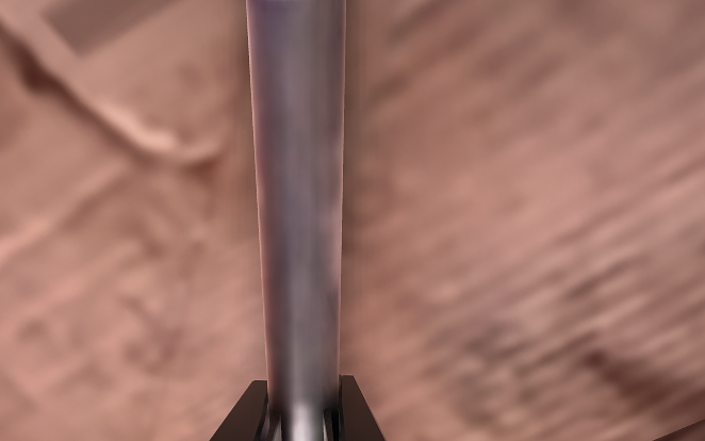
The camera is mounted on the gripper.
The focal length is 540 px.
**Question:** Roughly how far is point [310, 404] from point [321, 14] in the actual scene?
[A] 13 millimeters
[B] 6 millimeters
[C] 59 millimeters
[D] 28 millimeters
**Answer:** [C] 59 millimeters

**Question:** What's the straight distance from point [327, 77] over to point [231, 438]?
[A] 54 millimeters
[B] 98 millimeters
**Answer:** [A] 54 millimeters

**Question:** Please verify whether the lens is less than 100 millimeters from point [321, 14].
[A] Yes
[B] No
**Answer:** [A] Yes

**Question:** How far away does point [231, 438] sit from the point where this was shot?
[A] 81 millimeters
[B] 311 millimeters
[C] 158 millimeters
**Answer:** [A] 81 millimeters

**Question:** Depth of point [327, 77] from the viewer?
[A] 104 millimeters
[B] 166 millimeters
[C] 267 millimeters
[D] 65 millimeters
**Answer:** [D] 65 millimeters

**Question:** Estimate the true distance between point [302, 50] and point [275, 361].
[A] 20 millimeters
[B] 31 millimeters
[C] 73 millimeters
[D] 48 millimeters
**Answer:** [D] 48 millimeters

